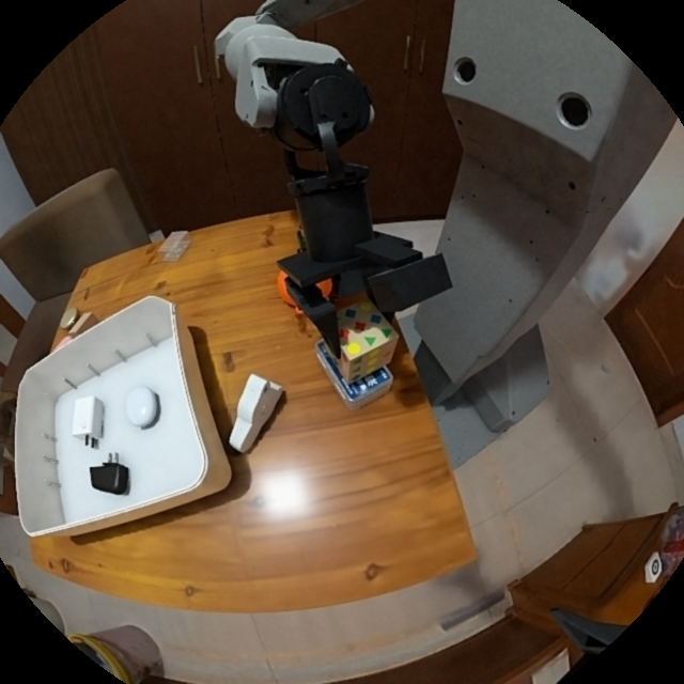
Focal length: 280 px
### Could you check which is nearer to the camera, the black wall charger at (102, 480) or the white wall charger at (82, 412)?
the black wall charger

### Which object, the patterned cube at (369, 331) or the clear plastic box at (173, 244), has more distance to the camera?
the clear plastic box

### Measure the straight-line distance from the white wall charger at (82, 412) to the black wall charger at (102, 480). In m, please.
roughly 0.106m

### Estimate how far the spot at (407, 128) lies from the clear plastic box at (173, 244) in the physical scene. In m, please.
roughly 1.308m

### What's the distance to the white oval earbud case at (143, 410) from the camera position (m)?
roughly 0.278m

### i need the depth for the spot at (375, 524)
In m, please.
roughly 0.249m

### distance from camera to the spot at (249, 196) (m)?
roughly 1.247m

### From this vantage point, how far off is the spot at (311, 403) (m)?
roughly 0.323m

